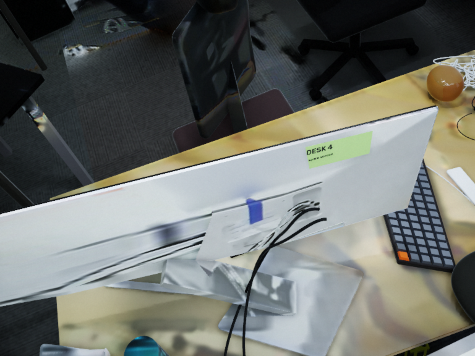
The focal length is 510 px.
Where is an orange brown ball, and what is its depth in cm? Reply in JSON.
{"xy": [445, 90], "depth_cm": 142.3}
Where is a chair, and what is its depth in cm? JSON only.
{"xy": [339, 25], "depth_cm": 218.8}
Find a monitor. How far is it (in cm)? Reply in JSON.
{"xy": [290, 308], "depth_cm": 118.4}
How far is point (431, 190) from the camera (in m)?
1.301
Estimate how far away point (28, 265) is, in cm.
100.8
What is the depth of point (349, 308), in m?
1.187
